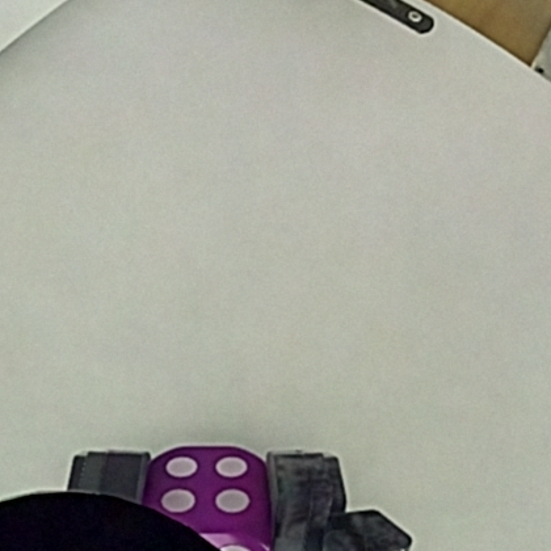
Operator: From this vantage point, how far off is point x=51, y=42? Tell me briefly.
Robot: In camera coordinates, point x=51, y=42 has a depth of 25.1 cm.
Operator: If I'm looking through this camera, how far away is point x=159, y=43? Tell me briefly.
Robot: The camera sees point x=159, y=43 at a depth of 25.4 cm.
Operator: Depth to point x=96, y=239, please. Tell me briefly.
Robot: Relative to the camera, point x=96, y=239 sits at a depth of 21.3 cm.
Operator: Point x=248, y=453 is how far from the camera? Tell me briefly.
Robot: The camera sees point x=248, y=453 at a depth of 14.7 cm.
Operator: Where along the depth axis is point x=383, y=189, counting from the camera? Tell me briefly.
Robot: The estimated depth of point x=383, y=189 from the camera is 23.2 cm.
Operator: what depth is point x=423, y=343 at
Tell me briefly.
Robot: Point x=423, y=343 sits 20.9 cm from the camera.
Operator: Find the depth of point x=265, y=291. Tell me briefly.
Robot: Point x=265, y=291 lies at roughly 21.1 cm from the camera.
